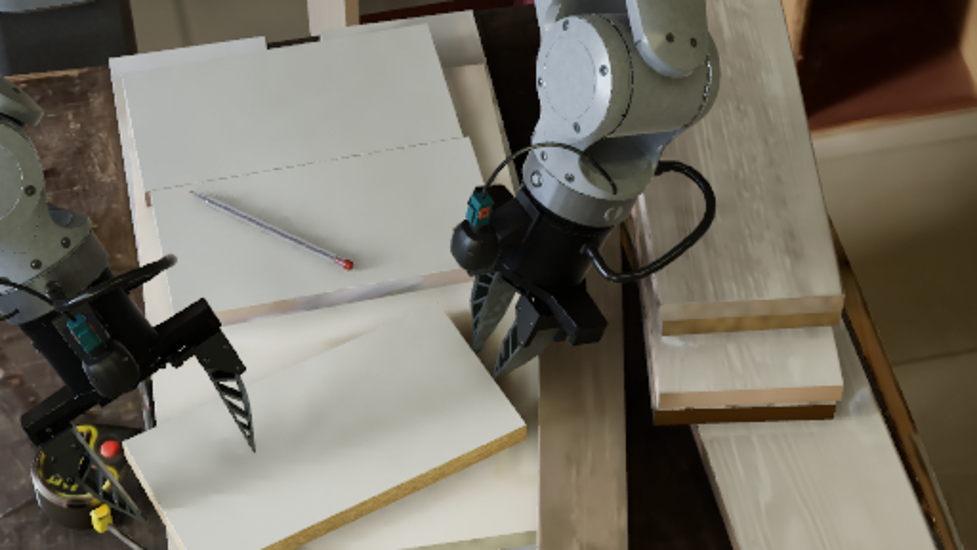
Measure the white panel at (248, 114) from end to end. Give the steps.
Real size ≈ 24.1 cm
Opposite edges: (134, 140), (442, 72)
Size in pixels = √((442 − 134)² + (140 − 72)²) = 315 px
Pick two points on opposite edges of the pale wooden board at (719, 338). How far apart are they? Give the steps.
Real size ≈ 12.8 cm
Opposite edges: (648, 342), (833, 334)
Size in pixels = √((833 − 648)² + (342 − 334)²) = 185 px
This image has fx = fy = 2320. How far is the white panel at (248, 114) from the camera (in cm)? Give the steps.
Distance = focal length × real size / size in pixels = 2320 × 24.1 / 315 = 177.5 cm
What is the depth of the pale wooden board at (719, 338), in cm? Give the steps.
Distance = focal length × real size / size in pixels = 2320 × 12.8 / 185 = 160.5 cm
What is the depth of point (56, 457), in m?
1.48
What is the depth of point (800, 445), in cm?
158.4
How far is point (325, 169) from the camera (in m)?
1.72
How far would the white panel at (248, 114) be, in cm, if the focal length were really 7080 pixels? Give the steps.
Distance = focal length × real size / size in pixels = 7080 × 24.1 / 315 = 541.7 cm
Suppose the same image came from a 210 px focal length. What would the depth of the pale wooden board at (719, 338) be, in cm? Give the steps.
Distance = focal length × real size / size in pixels = 210 × 12.8 / 185 = 14.5 cm
